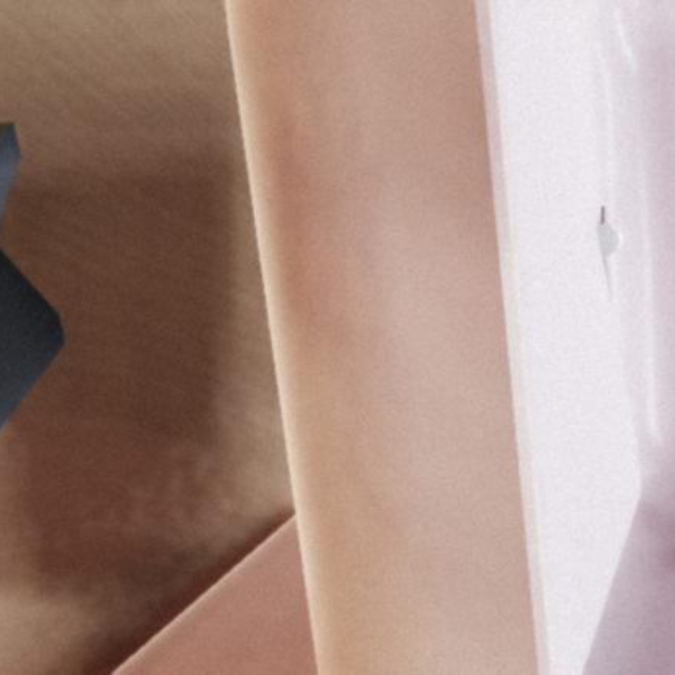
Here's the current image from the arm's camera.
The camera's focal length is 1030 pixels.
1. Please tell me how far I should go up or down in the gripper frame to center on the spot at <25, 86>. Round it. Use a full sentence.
The up/down move of the end effector in its own frame that lines it up with the spot at <25, 86> is 1 centimetre down.
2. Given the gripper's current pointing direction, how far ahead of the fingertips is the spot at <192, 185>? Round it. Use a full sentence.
The approach-axis offset between the TCP and the spot at <192, 185> is 12 centimetres.
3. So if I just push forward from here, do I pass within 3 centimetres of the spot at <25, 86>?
No
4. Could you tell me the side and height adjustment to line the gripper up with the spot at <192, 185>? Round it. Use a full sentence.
To aim the arm at the spot at <192, 185>, jog it 7 centimetres to the left and 5 centimetres down.
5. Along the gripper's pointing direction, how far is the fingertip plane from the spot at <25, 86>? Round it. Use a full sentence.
Counting only the direction the gripper points, the spot at <25, 86> is ahead of the jaw tips by 8 centimetres.
